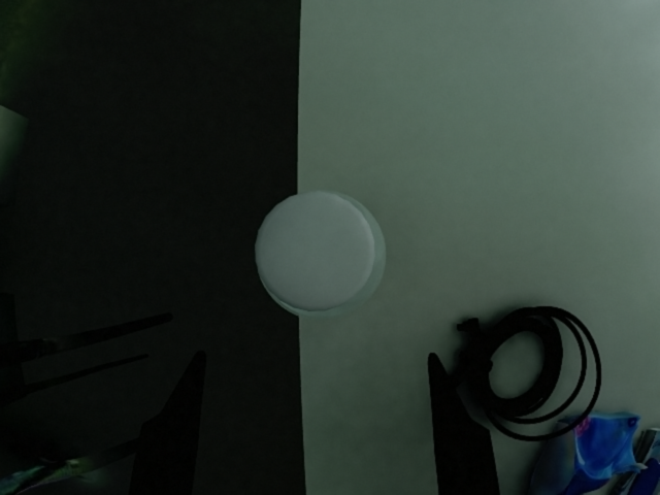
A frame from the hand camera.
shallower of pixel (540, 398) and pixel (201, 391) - Pixel (201, 391).
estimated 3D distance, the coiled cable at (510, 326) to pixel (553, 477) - 172 millimeters.
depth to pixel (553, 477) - 220 millimeters.
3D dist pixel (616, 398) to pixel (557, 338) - 151 millimeters.
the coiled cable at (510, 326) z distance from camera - 245 millimeters.
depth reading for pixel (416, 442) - 254 millimeters.
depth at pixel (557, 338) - 241 millimeters.
